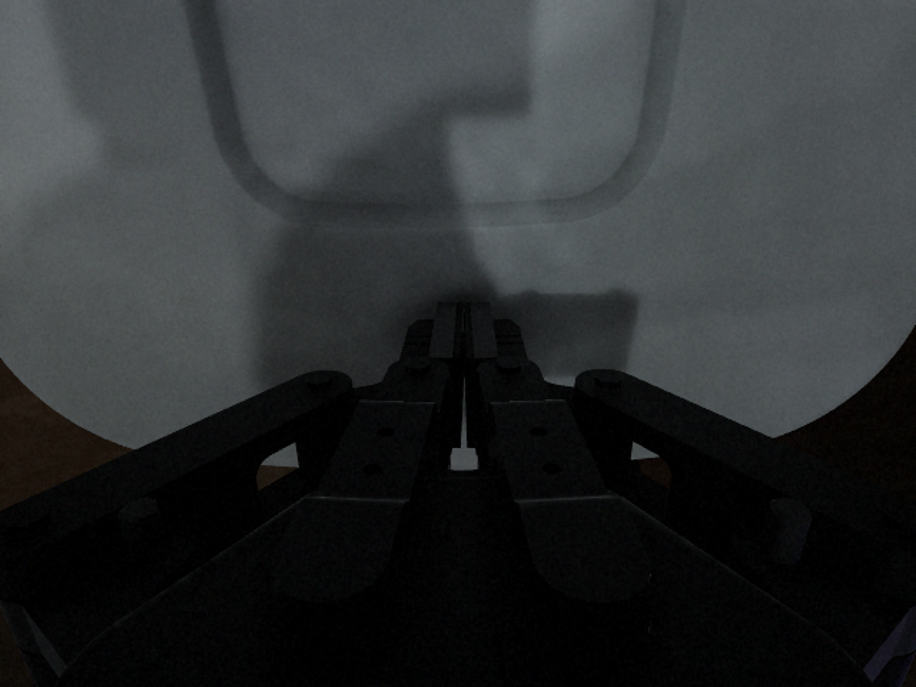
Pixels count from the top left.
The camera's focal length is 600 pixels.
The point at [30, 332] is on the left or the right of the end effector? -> left
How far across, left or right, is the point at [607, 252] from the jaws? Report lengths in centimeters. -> right 3.6 cm
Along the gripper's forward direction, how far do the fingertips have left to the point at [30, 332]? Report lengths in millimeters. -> 10 mm
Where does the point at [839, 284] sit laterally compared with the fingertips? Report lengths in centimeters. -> right 9.8 cm
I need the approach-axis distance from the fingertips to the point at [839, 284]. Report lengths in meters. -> 0.009 m
